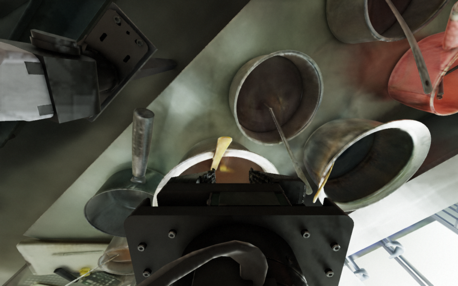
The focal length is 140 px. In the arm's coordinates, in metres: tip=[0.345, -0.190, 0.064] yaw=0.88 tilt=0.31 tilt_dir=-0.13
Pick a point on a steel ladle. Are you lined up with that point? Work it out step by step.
Steel ladle: pixel (421, 68)
Where the gripper would land: (225, 149)
Error right in the picture ≈ 0.352 m
Error up in the picture ≈ 0.105 m
Picture right, in the arm's axes = (cos(yaw), sin(yaw)) = (cos(0.88), sin(0.88)) = (0.637, 0.771)
Picture up, in the arm's axes = (-sin(yaw), cos(yaw)) = (-0.771, 0.637)
Move = error right × picture right + error up × picture up = 0.352 × (0.637, 0.771) + 0.105 × (-0.771, 0.637) = (0.143, 0.338) m
New position = tip + move = (0.345, -0.190) + (0.143, 0.338) = (0.488, 0.148) m
Length of the move = √(0.143² + 0.338²) = 0.367 m
Lined up (within 0.02 m)? 0.367 ≥ 0.02, so no
